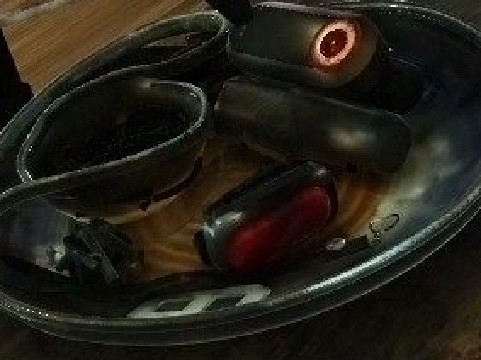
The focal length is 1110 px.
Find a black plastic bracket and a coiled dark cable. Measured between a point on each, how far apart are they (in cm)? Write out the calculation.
Black plastic bracket: at (116, 257), depth ≈ 51.7 cm
Coiled dark cable: at (148, 131), depth ≈ 59.1 cm
Gap in the image plane ≈ 7.1 cm
Depth gap = 59.1 − 51.7 = 7.4 cm
Distance = √(gap in the image plane² + depth gap²) = √(7.1² + 7.4²) = 10.3 cm
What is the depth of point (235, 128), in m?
0.559
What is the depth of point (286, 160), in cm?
55.1
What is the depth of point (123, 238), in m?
0.513
